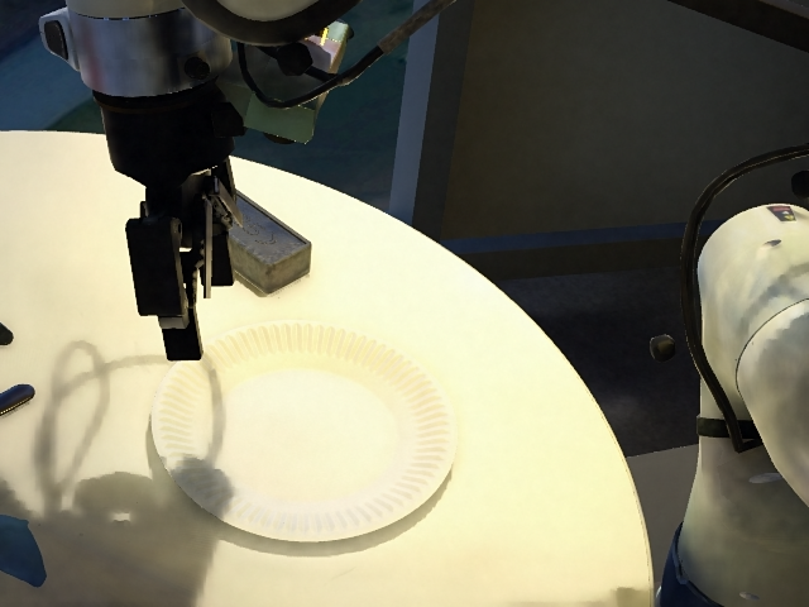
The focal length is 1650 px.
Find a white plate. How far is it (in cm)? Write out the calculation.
Pixel: (278, 400)
Opposite edges: (151, 431), (457, 431)
Span in pixels = 457 - 151 = 306 px
Actual span ≈ 22.3 cm
Depth = focal length · actual span / span in pixels = 1650 · 22.3 / 306 = 120.2 cm
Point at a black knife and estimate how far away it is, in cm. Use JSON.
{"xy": [18, 400], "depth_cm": 121.7}
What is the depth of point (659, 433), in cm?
288.0
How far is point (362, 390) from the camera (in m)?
1.265
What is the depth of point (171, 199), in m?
0.958
